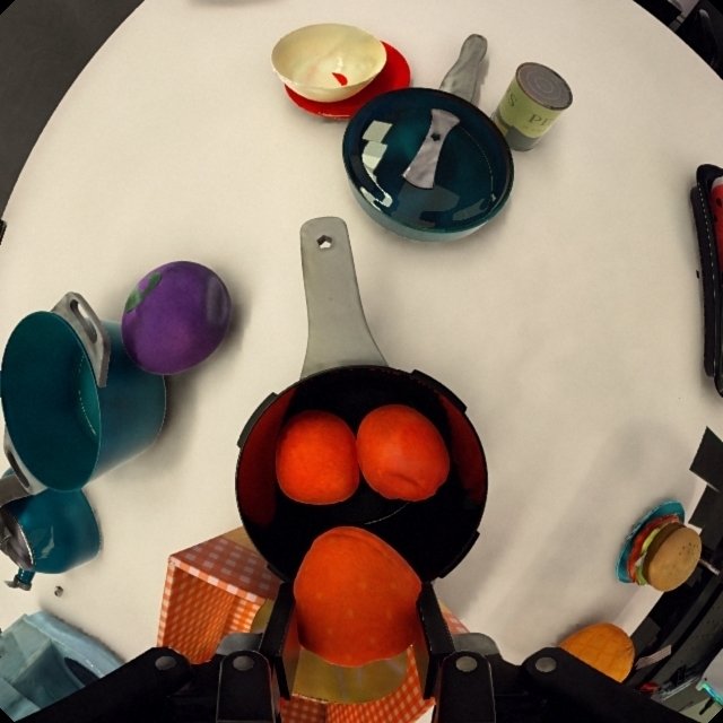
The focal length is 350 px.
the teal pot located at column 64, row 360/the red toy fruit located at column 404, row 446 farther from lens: The teal pot
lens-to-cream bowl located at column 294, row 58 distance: 189 mm
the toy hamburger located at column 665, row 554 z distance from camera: 183 mm
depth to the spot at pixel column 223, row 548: 168 mm
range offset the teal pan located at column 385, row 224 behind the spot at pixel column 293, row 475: 38 mm
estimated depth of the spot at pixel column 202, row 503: 231 mm
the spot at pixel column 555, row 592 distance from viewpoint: 237 mm
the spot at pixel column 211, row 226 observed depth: 219 mm
